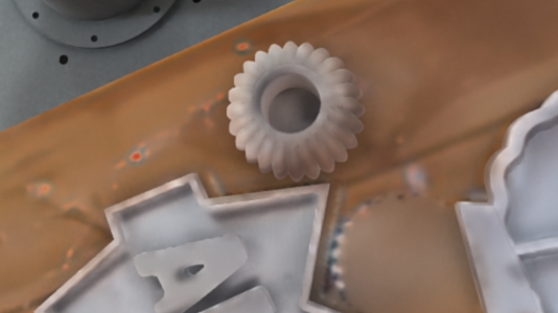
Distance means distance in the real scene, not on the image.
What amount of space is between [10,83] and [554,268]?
2.426 feet

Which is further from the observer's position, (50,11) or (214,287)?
(50,11)

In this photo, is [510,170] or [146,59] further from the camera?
[146,59]

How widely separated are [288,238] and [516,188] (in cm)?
8.8

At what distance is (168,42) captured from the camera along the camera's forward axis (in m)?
0.830

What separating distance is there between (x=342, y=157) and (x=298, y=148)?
1.9cm

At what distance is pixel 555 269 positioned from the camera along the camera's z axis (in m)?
0.271

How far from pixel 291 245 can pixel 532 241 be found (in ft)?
0.291

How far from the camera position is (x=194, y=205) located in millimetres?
288

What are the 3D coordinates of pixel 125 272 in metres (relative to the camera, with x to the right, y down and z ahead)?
(-0.066, 0.050, 0.289)

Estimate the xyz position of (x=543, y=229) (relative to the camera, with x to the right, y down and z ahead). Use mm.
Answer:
(97, 27, 272)

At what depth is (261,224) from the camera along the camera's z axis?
0.286 m

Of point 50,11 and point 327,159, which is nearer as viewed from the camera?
point 327,159

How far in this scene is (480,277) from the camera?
26.5 centimetres

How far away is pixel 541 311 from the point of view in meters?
0.263

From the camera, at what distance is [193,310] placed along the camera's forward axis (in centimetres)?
28.6

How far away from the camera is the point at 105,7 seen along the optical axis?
0.789 m

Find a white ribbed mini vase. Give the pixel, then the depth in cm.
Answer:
(284,122), 28.3 cm
